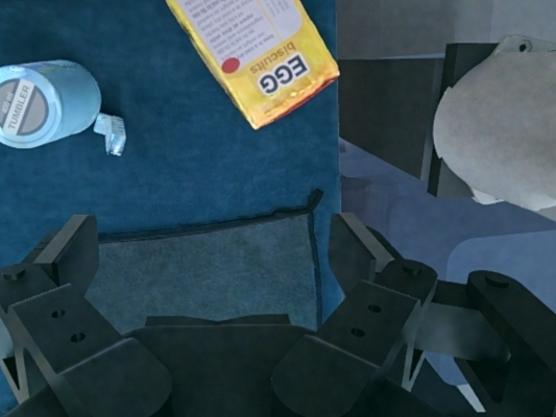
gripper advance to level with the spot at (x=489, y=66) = 26.9 cm
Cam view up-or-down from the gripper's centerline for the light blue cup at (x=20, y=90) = Up
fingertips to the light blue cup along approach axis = 18.6 cm
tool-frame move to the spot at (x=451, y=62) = 25.6 cm right; 5.8 cm up; 29.1 cm forward
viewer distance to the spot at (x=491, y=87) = 38.9 cm
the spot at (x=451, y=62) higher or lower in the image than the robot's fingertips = Higher
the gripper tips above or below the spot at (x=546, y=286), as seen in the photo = Above
